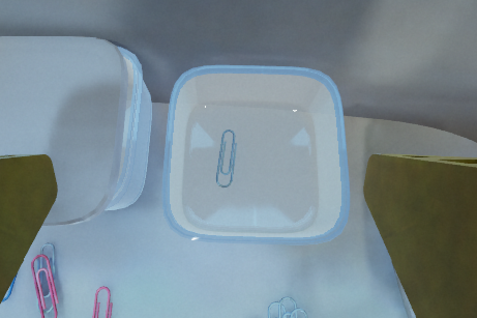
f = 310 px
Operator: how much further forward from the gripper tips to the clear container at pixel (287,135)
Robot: 7.4 centimetres along the approach axis.
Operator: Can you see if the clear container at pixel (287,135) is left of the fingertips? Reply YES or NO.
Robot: NO.
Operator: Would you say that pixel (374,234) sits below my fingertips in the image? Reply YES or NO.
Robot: YES.
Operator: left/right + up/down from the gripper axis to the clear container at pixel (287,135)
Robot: The alignment correction needed for the clear container at pixel (287,135) in the end effector's frame is 3.8 centimetres right and 1.8 centimetres down.
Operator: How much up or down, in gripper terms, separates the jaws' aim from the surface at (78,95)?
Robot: Around 1.3 centimetres up, I think.
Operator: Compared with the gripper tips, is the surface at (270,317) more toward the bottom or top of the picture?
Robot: The surface at (270,317) is nearer the bottom of the picture than the gripper tips.
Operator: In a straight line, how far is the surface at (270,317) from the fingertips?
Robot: I'd put it at 9.3 centimetres.
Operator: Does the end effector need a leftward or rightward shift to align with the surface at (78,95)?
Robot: Hmm, left.
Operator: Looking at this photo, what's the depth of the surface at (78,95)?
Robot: The camera is 12.9 centimetres from the surface at (78,95).
